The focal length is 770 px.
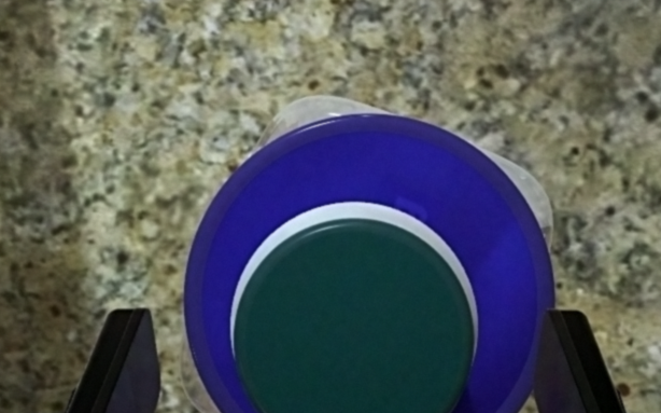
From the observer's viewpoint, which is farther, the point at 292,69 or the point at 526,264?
the point at 292,69

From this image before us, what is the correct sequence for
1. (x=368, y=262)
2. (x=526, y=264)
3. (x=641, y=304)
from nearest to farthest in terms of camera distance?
(x=368, y=262)
(x=526, y=264)
(x=641, y=304)

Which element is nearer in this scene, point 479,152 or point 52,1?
point 479,152

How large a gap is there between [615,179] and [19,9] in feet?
1.094

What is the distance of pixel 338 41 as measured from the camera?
1.359 feet

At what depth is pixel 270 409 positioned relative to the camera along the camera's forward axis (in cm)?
12.5

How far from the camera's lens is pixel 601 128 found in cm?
40.6

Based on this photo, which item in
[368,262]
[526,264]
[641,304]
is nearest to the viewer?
[368,262]

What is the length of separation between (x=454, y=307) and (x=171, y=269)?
302mm

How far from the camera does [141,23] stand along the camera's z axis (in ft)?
1.372

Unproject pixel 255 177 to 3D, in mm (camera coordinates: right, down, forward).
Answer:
(-23, -9, 235)

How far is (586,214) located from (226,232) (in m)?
0.238

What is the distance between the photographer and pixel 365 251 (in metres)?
0.127

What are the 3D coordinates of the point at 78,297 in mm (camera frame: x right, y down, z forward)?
(-133, 48, 409)

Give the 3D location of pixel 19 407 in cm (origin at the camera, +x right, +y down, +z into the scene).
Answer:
(-16.2, 10.5, 40.6)

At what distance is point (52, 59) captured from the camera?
0.418 meters

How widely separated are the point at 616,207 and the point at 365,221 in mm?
312

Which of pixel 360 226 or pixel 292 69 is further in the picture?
pixel 292 69

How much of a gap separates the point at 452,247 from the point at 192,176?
0.213 meters

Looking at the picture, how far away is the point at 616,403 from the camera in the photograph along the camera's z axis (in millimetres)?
120

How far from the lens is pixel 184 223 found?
410 millimetres

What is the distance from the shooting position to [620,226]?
1.320 feet
